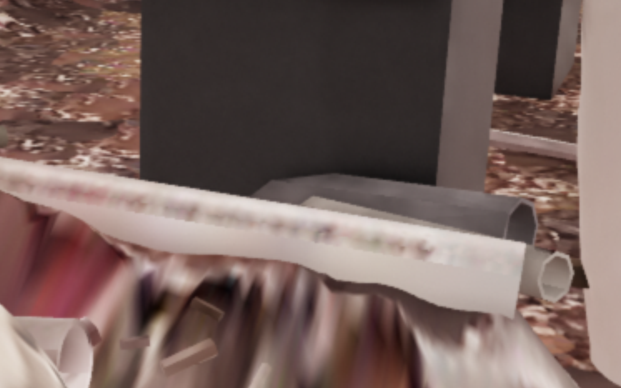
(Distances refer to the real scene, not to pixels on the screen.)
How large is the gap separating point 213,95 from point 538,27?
43.0cm

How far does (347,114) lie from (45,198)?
17.8cm

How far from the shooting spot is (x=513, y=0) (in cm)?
96.6

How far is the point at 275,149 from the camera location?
1.951 ft

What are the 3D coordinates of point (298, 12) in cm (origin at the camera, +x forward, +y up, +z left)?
(57.4, 7.8, 0.5)

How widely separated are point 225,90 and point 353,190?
0.075 meters

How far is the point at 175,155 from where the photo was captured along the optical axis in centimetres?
61.0

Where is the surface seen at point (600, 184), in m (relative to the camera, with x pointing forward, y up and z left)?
(0.498, 0.004, -0.108)

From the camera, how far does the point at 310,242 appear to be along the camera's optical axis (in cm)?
42.8

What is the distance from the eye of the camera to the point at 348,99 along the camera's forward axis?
1.896 ft

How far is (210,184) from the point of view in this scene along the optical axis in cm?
60.9

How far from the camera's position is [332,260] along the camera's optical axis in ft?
1.402

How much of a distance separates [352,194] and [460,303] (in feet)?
0.507

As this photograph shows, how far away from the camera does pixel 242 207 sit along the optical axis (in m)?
0.436
